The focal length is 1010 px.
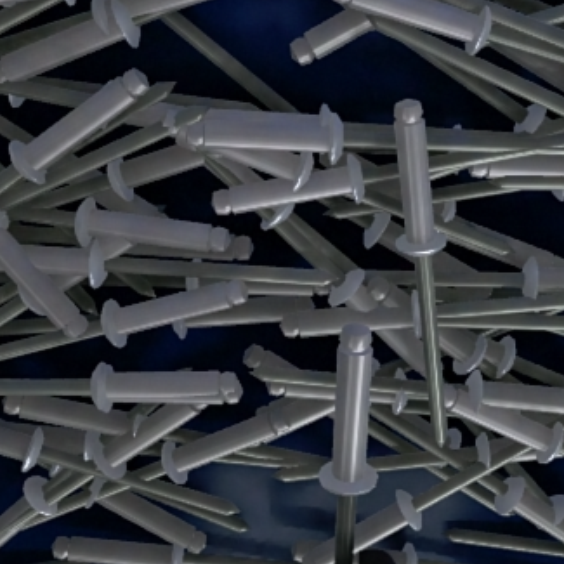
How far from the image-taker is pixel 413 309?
0.408 ft

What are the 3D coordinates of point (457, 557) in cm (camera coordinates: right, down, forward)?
(2.6, 4.2, 15.2)

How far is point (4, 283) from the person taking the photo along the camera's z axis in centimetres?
13.6

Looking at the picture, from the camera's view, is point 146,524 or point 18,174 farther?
point 146,524

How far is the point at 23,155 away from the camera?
0.12 metres

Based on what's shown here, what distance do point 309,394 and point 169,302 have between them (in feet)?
0.07

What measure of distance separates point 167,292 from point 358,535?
0.139 feet

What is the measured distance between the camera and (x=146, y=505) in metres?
0.14

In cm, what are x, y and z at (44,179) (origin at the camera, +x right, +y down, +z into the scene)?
(-2.8, -1.2, 12.0)

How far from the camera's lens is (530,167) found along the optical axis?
0.390 ft

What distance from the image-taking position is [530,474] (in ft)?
0.48

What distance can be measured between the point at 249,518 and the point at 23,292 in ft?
0.16

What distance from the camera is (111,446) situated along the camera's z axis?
0.14 meters

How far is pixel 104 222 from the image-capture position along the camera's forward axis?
0.400ft

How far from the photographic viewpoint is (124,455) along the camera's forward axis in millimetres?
135

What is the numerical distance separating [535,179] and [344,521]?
0.152 ft

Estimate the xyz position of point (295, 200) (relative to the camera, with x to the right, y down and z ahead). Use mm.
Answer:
(2, -10, 120)

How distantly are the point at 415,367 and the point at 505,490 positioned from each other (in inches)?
0.94

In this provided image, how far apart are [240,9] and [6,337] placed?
5.4 cm
